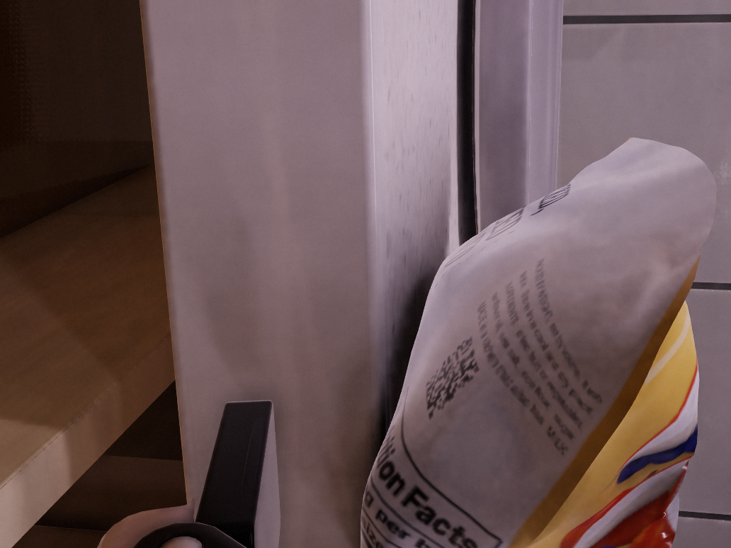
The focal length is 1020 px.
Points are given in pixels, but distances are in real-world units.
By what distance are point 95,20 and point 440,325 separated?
27.1cm

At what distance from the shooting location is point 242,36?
16.0 centimetres

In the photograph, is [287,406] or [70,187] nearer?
[287,406]

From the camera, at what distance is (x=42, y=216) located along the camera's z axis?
1.183 feet

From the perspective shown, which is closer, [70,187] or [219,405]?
[219,405]

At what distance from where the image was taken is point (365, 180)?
163 mm

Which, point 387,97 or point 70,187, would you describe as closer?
point 387,97

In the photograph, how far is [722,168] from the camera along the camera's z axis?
757 mm

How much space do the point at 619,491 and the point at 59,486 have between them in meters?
0.106

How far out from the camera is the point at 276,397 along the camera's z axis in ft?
0.585

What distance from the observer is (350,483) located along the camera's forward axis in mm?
180

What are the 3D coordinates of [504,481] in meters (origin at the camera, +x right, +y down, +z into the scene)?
(0.020, 0.030, 0.148)

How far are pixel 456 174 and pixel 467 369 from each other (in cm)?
11.6

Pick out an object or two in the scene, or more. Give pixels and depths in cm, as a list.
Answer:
- snack bag [518, 367]: 14.7 cm

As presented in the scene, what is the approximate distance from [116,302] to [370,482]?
0.130 m

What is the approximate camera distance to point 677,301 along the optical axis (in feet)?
0.395

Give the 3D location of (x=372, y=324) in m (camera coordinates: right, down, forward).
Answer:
(0.001, 0.008, 0.171)

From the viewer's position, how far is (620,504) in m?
0.158
